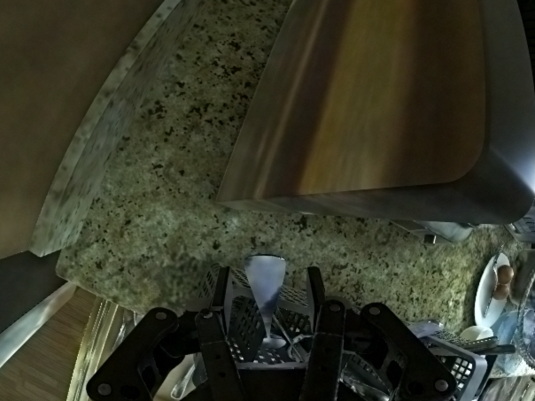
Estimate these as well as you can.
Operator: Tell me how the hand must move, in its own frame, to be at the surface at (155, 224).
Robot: Shift 13.1 centimetres left, 3.3 centimetres down and 14.8 centimetres forward.
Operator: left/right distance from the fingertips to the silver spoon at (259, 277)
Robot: Should be 0.6 centimetres left.
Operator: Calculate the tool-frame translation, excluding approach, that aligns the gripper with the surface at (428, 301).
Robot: To line the gripper up with the surface at (428, 301) in its own frame, it should move 29.5 centimetres right and 22.4 centimetres down.
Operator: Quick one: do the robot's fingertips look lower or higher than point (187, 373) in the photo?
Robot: In the photo, the robot's fingertips appear higher than point (187, 373).
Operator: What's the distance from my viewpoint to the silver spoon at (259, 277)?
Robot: It's about 18.3 centimetres away.
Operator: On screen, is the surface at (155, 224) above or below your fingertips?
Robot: The surface at (155, 224) appears above the fingertips in the shot.
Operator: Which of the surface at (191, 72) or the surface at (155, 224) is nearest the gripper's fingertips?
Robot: Go with the surface at (155, 224).
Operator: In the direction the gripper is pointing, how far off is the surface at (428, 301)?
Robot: About 21.6 centimetres, forward only.
